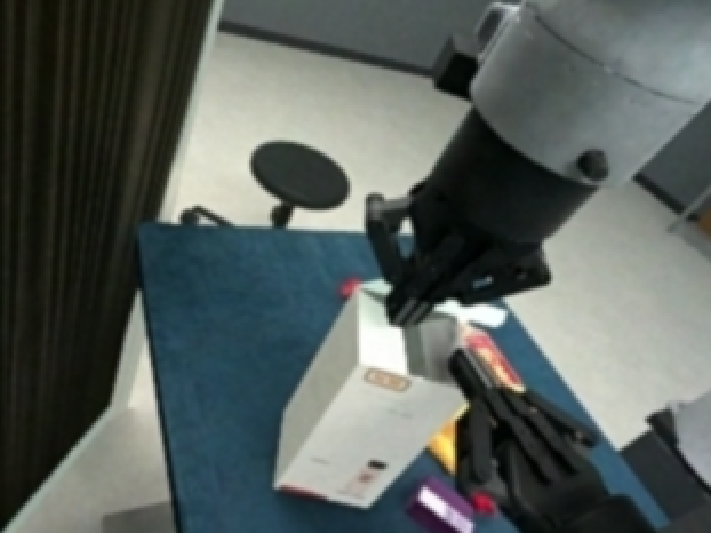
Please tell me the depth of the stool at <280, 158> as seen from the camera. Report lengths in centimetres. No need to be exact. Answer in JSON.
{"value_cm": 154}
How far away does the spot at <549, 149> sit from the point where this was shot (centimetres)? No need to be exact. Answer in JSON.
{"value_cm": 22}
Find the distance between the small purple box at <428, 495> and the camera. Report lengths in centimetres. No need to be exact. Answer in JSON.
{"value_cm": 55}
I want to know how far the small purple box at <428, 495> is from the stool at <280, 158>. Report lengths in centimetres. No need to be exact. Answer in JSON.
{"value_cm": 119}
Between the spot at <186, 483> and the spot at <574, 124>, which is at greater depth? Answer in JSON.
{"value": "spot at <186, 483>"}
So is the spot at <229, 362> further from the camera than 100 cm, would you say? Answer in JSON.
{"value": false}
